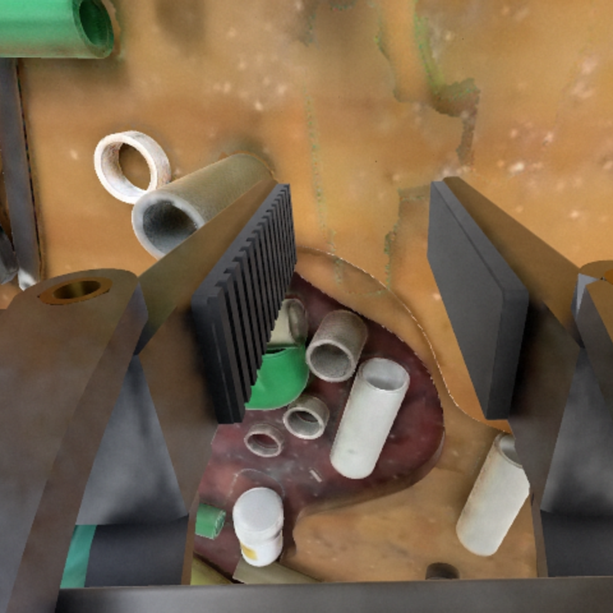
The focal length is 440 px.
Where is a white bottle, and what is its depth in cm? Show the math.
Position in the image: (254, 521)
Edges: (234, 526), (282, 526)
Span in pixels = 282 - 234 = 48 px
True span ~ 3.1 cm
Depth = focal length * true span / span in pixels = 440 * 3.1 / 48 = 28.4 cm
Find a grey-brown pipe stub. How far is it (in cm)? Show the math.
Position in the image: (332, 353)
Edges: (323, 379), (348, 311)
Span in pixels = sqrt((348 - 323)**2 + (379 - 311)**2) = 72 px
True span ~ 3.5 cm
Depth = focal length * true span / span in pixels = 440 * 3.5 / 72 = 21.4 cm
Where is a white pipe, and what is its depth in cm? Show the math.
Position in the image: (372, 414)
Edges: (345, 408), (390, 428)
Span in pixels = sqrt((390 - 345)**2 + (428 - 408)**2) = 49 px
True span ~ 2.6 cm
Depth = focal length * true span / span in pixels = 440 * 2.6 / 49 = 23.3 cm
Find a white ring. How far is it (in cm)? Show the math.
Position in the image: (143, 142)
Edges: (101, 182), (159, 146)
Span in pixels = sqrt((159 - 101)**2 + (182 - 146)**2) = 68 px
True span ~ 2.9 cm
Depth = focal length * true span / span in pixels = 440 * 2.9 / 68 = 18.8 cm
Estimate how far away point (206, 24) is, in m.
0.156
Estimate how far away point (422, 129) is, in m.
0.158
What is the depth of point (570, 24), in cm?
13.5
